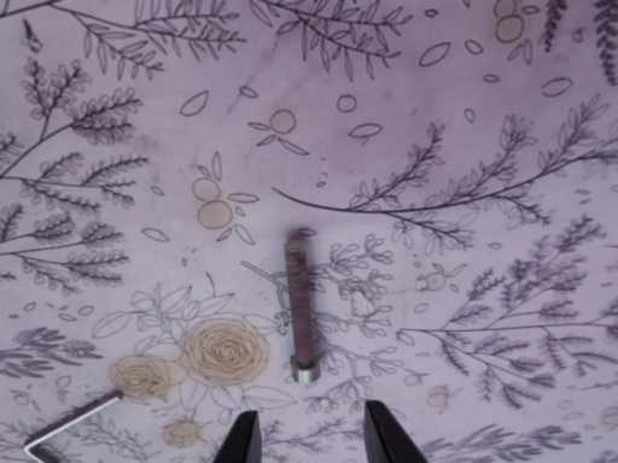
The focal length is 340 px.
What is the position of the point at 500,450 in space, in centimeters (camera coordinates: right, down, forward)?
(10.5, 12.1, 18.8)

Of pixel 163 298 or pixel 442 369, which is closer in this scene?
pixel 163 298

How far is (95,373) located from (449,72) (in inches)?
7.39

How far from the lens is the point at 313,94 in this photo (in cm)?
11.3

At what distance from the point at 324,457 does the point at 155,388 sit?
0.096 meters

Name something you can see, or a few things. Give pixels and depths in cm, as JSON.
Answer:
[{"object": "hex key", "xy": [58, 427], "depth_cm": 15.9}]

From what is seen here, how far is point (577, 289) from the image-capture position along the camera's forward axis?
15.0 centimetres

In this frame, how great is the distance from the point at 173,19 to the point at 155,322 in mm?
113

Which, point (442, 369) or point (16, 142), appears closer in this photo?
point (16, 142)

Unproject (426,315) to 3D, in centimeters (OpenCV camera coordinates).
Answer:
(5.2, 3.7, 15.0)

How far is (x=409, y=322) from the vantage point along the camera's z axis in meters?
0.151

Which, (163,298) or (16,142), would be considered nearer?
(16,142)

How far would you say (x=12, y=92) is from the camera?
0.355 feet

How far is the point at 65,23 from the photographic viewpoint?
0.102 meters

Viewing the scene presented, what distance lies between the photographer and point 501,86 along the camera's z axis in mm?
116

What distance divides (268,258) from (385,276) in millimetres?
49

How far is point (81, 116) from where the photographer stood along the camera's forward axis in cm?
11.2

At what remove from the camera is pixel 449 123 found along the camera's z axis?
0.119 m
